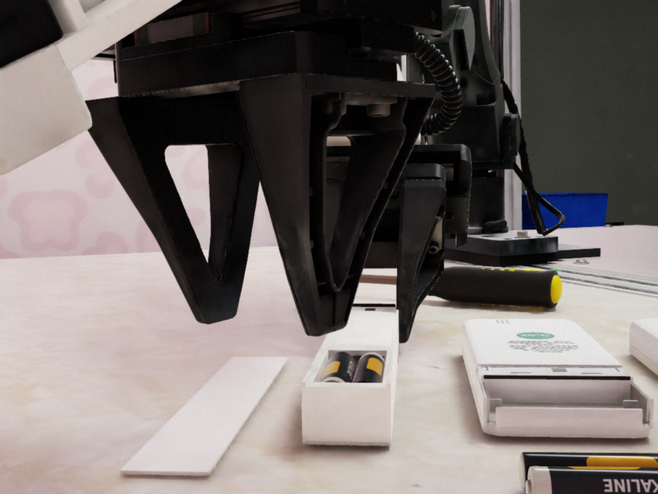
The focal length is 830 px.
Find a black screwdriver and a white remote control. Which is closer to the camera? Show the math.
Black screwdriver: at (510, 294), depth ~ 51.8 cm
White remote control: at (556, 382), depth ~ 28.4 cm
Comparison: 28.4 < 51.8
Closer to the camera: white remote control
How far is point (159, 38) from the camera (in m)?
0.233
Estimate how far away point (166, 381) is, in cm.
34.8
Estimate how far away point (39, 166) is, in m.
1.000
